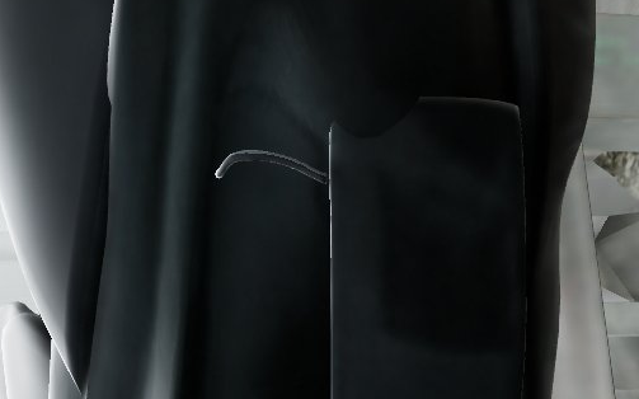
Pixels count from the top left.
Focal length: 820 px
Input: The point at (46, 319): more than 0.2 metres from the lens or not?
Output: no
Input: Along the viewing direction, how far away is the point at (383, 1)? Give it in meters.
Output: 0.133 metres
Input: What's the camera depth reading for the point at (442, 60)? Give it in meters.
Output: 0.133 metres
